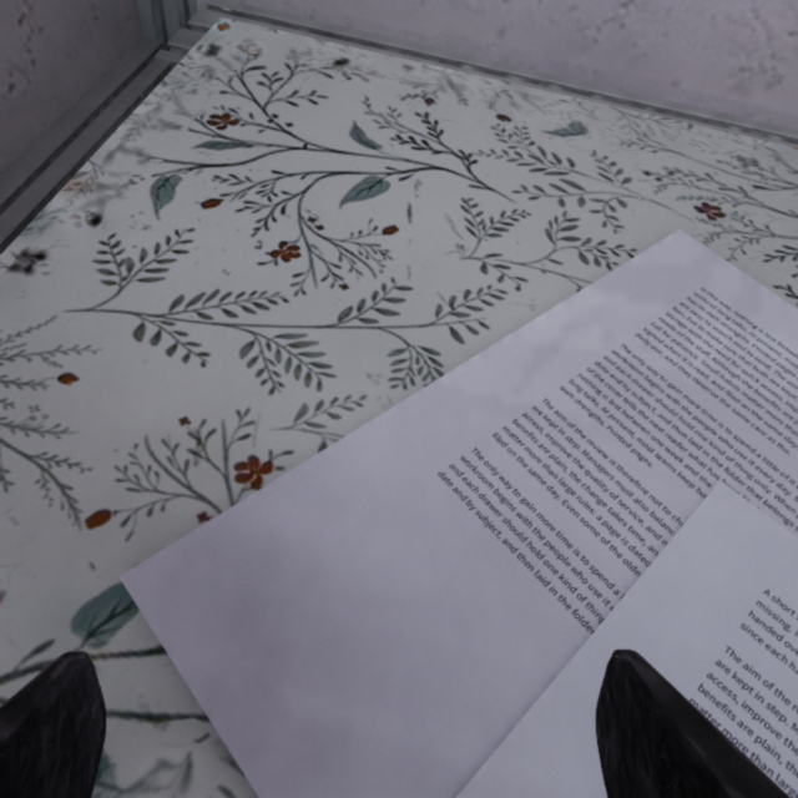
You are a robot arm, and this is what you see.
> Lateral offset direction of the point at (207,506) relative to the TCP: left or right?
left
> For alignment with the white printed paper seen at (490,549), is a rightward move of the end effector required? Reply YES or NO.
YES
> How much space is there between your fingertips and the point at (422,742) in meters? Round it. Number only.
0.11
> Please estimate how far the white printed paper seen at (490,549) lies ahead of the gripper tips along its pointing axis. Use meters. Round it. Number only.
0.11
> How far ahead along the tool axis is the point at (311,597) from the TCP in meters? Round it. Number only.
0.09
> How far forward along the tool axis does the point at (207,506) sit relative to the gripper's fingertips in meters? Round it. Number only.
0.12
> How far must I translate sideways so my jaws align with the point at (311,597) in meters? Round it. Number only. Count right as positive.
-0.02
